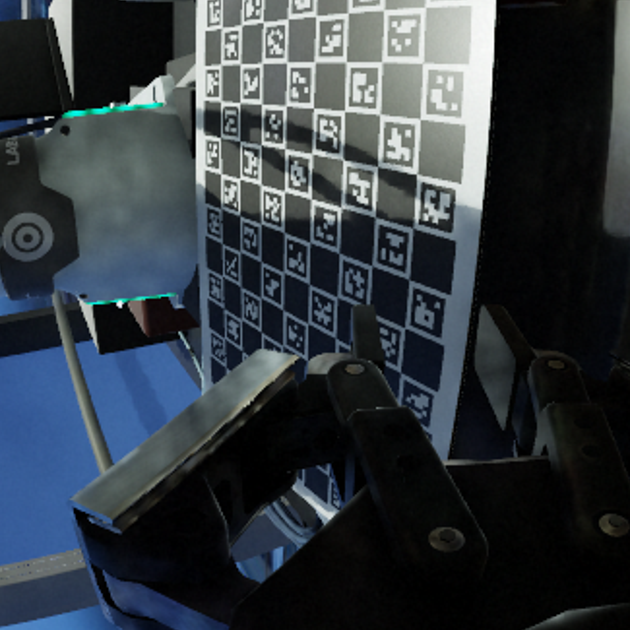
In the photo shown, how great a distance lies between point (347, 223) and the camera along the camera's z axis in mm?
232

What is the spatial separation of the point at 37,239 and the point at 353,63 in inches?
9.28

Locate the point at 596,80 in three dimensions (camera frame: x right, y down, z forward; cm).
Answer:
(10.3, -8.2, 17.6)

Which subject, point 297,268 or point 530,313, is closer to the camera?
point 530,313

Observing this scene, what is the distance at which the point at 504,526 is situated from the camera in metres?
0.083

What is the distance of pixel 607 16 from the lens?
6.43 inches

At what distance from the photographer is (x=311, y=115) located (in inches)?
9.20

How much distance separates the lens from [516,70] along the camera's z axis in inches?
8.16

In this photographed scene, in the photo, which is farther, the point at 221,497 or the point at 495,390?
the point at 495,390

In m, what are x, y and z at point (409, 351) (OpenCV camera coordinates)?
(0.037, 0.015, 0.222)

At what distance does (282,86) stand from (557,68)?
12.2 cm

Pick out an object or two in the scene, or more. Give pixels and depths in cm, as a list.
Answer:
- laptop (14, 61): 60.2 cm

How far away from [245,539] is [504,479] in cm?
114.6

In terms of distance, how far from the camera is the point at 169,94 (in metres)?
0.378

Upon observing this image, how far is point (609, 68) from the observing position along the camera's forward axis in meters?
0.170

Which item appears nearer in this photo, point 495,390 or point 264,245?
point 495,390

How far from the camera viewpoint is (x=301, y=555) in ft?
0.260

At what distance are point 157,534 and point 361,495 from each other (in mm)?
35
